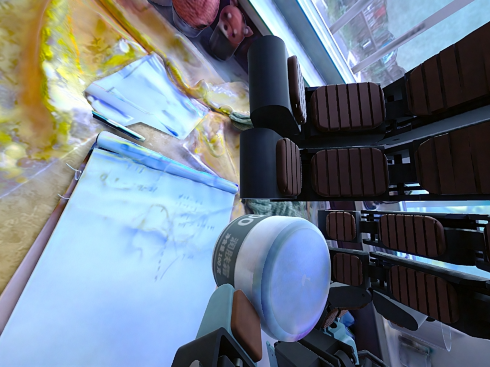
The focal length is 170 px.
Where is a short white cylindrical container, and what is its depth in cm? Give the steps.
Pixel: (237, 230)
Opposite edges: (216, 283), (251, 214)
Span in the image = √((251 - 216)² + (283 - 214)²) = 77 px
True span ≈ 5.0 cm
Depth = focal length × true span / span in the image = 170 × 5.0 / 77 = 11.0 cm
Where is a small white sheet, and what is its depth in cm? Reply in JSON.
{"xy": [177, 118], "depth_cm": 28.0}
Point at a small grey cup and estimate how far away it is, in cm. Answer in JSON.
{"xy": [185, 27], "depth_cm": 30.1}
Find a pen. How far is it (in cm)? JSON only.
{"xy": [126, 131], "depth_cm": 22.9}
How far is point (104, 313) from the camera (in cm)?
19.3
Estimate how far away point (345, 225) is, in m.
0.106
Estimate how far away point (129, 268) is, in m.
0.213
